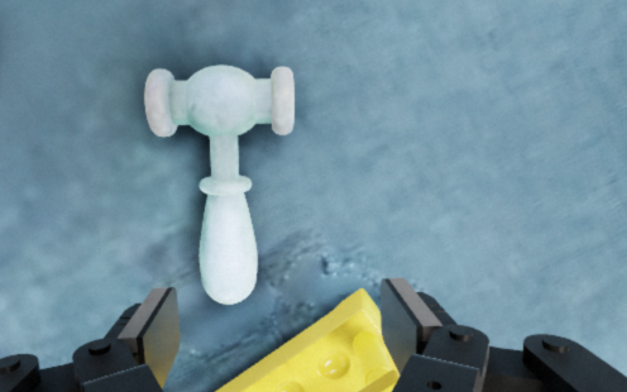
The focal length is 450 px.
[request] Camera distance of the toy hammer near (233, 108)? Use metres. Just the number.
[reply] 0.213
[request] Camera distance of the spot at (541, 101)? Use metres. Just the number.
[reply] 0.260
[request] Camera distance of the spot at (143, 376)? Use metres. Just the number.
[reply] 0.083
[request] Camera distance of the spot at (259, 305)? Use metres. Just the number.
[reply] 0.267
